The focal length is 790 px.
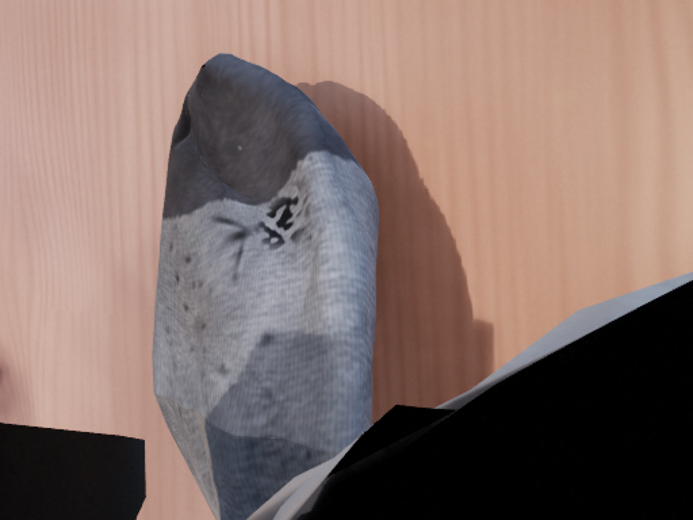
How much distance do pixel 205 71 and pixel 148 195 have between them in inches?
3.05

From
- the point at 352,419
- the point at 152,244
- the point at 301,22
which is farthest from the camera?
the point at 152,244

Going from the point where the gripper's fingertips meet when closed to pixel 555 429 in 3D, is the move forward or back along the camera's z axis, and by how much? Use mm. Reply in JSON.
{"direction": "back", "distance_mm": 119}

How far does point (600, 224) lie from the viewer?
5.44 inches

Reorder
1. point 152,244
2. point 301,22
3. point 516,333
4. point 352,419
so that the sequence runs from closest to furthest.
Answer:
point 352,419, point 516,333, point 301,22, point 152,244

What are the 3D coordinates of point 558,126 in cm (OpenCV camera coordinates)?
(3.8, -2.4, 14.2)

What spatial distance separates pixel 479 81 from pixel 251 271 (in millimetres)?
57

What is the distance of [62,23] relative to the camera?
0.240m

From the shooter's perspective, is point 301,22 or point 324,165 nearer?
point 324,165

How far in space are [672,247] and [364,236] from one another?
51 millimetres

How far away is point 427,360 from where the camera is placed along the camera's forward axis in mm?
163

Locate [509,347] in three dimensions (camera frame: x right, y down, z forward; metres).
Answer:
(0.031, 0.017, 0.151)

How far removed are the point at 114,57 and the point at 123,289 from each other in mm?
66

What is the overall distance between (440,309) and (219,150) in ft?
0.177

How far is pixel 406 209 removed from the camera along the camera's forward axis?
0.164 metres

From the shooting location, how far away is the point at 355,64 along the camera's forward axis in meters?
0.170

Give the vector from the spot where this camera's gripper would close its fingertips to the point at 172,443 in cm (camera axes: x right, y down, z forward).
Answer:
(-4.1, 1.6, 8.1)

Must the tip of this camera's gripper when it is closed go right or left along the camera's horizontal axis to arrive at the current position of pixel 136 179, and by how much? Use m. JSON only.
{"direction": "left", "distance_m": 0.053}

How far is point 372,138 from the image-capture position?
0.168 meters

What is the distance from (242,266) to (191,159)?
3.1cm

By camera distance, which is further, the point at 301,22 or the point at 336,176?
the point at 301,22

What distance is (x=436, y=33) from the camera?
157 mm

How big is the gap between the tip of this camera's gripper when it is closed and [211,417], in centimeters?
2.0

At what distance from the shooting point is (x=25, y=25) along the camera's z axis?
25.3cm

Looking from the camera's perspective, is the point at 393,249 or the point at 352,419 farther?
the point at 393,249

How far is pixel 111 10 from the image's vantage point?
22.4cm

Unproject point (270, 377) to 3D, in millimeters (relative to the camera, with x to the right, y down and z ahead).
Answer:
(-13, 19, 131)
